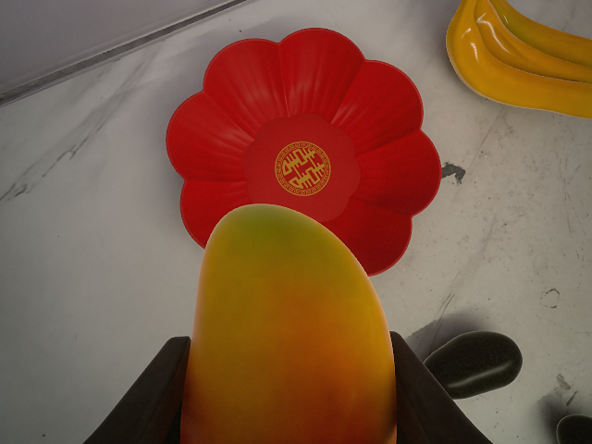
Taking depth into account, the surface at [338, 272] and the surface at [467, 154] are 40.3 centimeters apart.
Along the camera's viewing axis, the surface at [467, 154] is 42.7 centimeters out.
Looking through the camera, the surface at [16, 71] is about 40.5 centimeters away.
From the viewpoint of this photo, the surface at [528, 33] is 41.7 centimeters away.
The surface at [117, 179] is more remote from the camera than the surface at [338, 272] by 31.4 centimeters.
